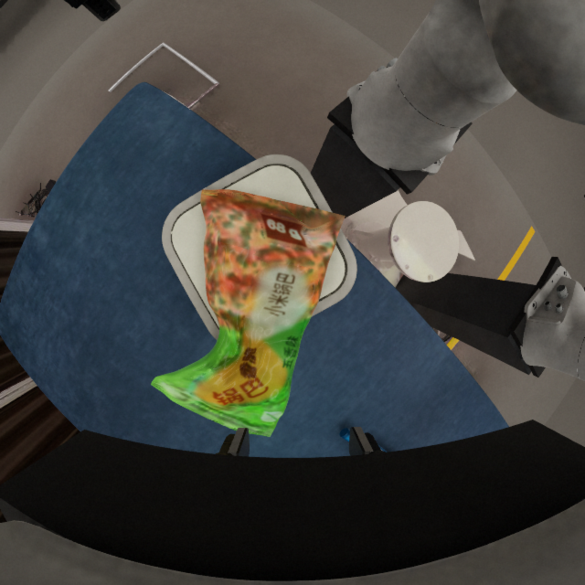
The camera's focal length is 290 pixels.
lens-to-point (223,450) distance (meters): 0.154
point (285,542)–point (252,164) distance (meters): 0.245
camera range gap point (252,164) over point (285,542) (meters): 0.202
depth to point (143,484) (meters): 0.029
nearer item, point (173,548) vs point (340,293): point (173,548)
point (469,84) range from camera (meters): 0.164
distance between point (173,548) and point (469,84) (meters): 0.297
